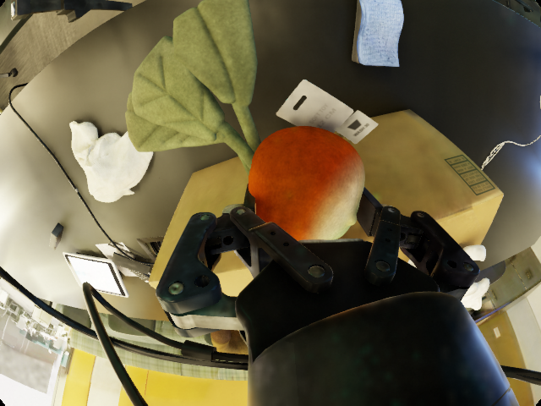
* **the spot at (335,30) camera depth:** 28.5 centimeters
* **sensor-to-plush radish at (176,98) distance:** 13.1 centimeters
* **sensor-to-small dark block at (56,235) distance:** 52.9 centimeters
